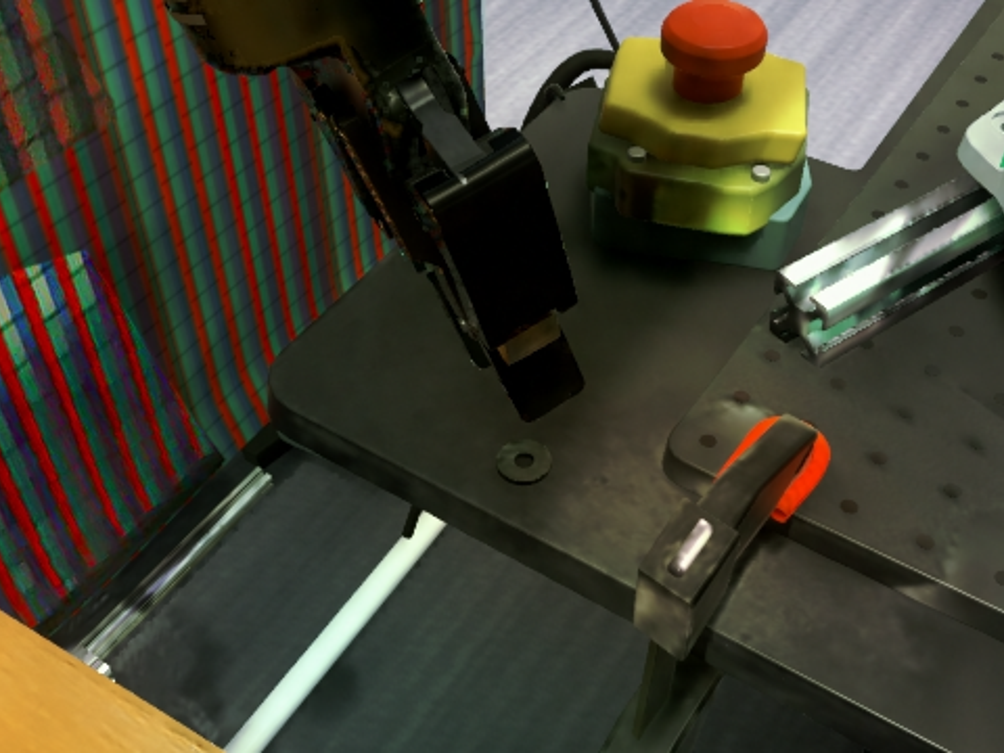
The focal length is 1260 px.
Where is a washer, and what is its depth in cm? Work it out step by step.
Position in the image: (530, 477)
Opposite edges: (496, 462), (551, 462)
Span in the image = 551 − 496 = 55 px
Real span ≈ 1.9 cm
Depth = focal length × real span / span in the image = 1260 × 1.9 / 55 = 43.5 cm
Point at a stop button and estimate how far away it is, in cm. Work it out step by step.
Position in the image: (699, 120)
Opposite edges: (595, 115), (807, 143)
Span in the image = √((807 − 595)² + (143 − 115)²) = 214 px
Real span ≈ 8.2 cm
Depth = focal length × real span / span in the image = 1260 × 8.2 / 214 = 48.3 cm
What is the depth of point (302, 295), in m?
1.349
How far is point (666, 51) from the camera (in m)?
0.477
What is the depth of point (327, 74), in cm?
32.3
